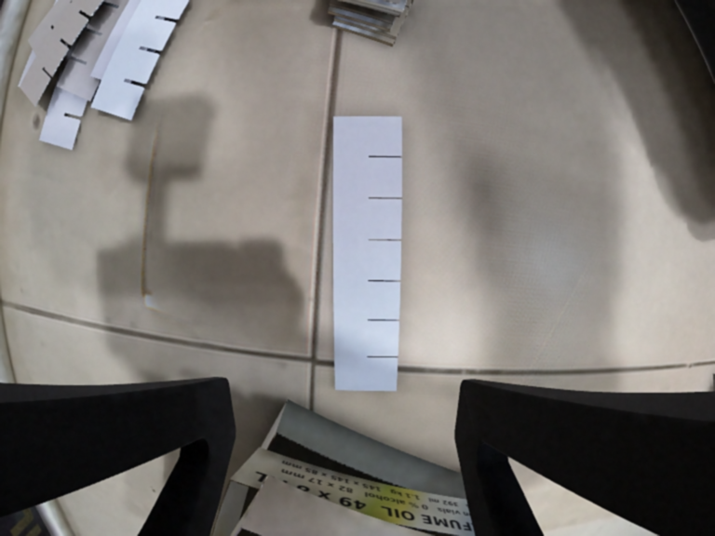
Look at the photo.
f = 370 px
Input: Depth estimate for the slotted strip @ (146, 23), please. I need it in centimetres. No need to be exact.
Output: 15 centimetres
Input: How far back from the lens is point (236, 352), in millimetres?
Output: 193 millimetres
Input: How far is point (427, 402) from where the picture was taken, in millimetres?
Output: 196 millimetres
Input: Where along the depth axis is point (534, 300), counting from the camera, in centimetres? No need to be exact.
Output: 19 centimetres
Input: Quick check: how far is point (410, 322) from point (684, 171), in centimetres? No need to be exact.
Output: 21 centimetres
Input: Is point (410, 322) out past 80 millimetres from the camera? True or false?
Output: True
